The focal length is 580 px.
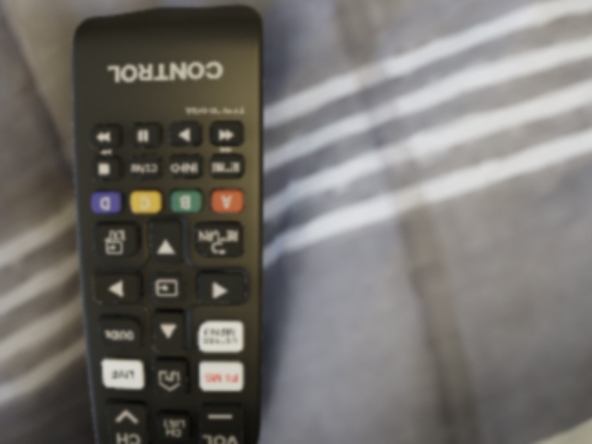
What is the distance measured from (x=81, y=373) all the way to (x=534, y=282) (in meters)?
0.115

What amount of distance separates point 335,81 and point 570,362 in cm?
8.6

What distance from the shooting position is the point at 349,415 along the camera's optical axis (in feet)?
0.416

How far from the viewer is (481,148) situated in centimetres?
12.6

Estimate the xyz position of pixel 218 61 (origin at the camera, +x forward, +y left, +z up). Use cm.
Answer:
(12.1, 1.6, 3.5)

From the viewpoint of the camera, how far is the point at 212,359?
130 millimetres

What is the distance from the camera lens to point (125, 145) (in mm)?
122

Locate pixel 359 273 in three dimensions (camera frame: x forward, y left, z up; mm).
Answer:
(128, -14, -11)

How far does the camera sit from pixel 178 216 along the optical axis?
125 mm

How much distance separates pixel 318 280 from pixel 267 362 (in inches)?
0.95

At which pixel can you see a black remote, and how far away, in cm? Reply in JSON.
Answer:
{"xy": [192, 380], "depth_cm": 13.1}

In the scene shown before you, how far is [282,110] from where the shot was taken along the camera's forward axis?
0.456 ft

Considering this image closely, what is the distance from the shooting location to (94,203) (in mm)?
122

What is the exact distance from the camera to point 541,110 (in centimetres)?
12.5
